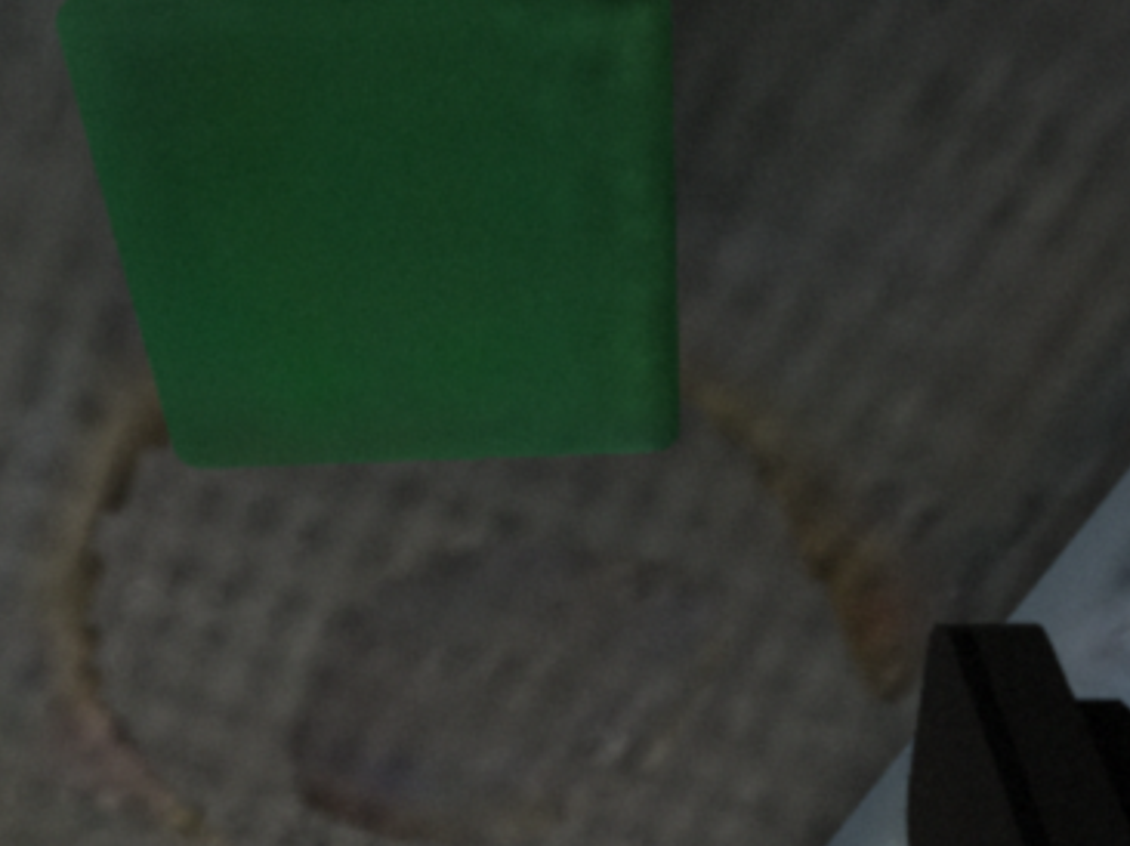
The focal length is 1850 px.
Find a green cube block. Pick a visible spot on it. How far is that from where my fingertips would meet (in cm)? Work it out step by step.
Where the fingertips would meet: at (389, 697), depth ≈ 13.5 cm
Green cube block: at (492, 152), depth ≈ 17.6 cm
Forward = object depth - fingertip depth = 17.6 - 13.5 = 4.1 cm
Right of the fingertips ≈ 0.7 cm
Down from the fingertips ≈ -4.5 cm
Straight-line distance = √(forward² + right² + down²) = √(4.1² + 0.7² + (-4.5)²) = 6.1 cm
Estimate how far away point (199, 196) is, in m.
0.178
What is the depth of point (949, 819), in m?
0.124
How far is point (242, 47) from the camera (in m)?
0.171
